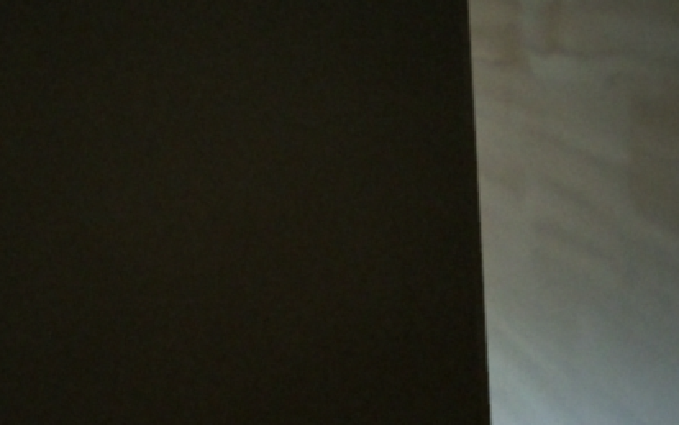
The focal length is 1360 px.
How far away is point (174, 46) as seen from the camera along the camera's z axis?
0.524 feet

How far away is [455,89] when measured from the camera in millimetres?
167

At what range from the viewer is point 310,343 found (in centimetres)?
16.2

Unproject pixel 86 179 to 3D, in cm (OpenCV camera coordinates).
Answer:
(-3.0, -0.4, 15.7)

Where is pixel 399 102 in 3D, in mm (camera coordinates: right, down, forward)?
(7, -13, 165)

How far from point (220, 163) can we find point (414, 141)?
24mm

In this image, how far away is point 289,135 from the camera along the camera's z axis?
0.532 ft

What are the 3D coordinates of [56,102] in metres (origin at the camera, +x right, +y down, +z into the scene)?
(-0.033, -0.013, 0.157)

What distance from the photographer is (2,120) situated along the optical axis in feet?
0.509

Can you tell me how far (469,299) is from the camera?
167 millimetres

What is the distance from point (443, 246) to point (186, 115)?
35mm

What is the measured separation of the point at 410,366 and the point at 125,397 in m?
0.034

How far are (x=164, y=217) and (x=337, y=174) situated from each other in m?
0.021

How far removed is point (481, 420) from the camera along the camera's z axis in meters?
0.167

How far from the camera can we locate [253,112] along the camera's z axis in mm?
161

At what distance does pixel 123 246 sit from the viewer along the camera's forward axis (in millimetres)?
158
